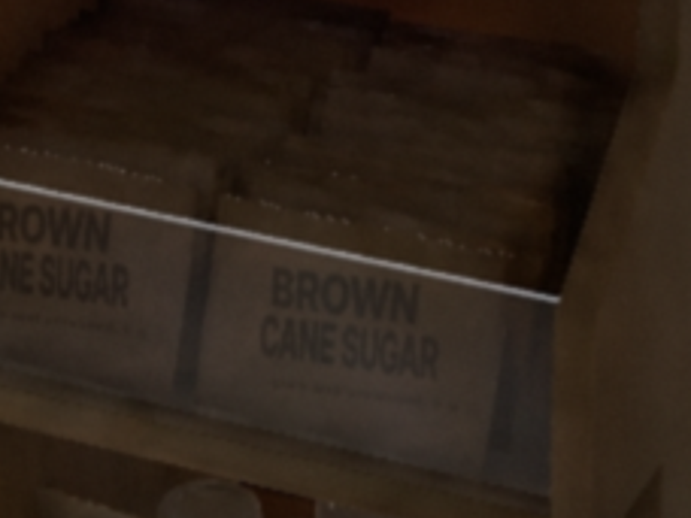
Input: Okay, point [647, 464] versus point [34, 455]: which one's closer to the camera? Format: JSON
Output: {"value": "point [647, 464]"}
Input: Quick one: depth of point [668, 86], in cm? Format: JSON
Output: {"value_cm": 66}
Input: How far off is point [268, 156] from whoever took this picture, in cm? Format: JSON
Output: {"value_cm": 72}
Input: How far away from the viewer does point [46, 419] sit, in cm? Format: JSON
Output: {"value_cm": 71}
